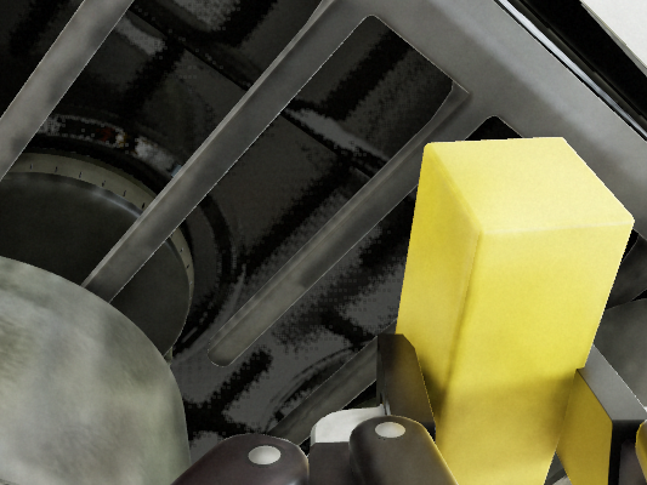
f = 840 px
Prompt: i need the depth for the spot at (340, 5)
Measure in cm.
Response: 22.6 cm

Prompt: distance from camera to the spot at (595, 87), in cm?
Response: 29.8 cm

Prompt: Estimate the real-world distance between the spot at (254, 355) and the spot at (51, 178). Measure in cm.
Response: 14.0 cm

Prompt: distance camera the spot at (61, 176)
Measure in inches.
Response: 12.0 in

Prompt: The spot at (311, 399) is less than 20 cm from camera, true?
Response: no

